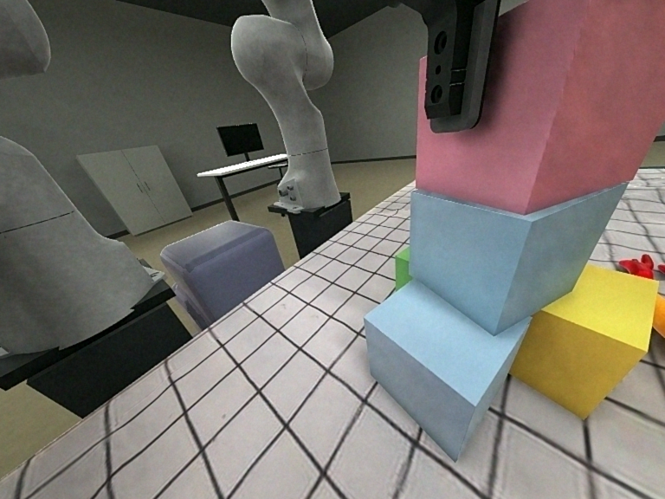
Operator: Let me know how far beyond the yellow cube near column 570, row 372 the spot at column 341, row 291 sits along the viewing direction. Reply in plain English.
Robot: Close to 14.7 centimeters.
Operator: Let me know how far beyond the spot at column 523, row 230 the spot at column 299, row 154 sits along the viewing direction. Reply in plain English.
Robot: Close to 43.7 centimeters.
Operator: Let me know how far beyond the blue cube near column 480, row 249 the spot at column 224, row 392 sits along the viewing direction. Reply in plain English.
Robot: Close to 7.6 centimeters.
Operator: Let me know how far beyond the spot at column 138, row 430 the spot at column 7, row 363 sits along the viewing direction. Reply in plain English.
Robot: Close to 6.8 centimeters.
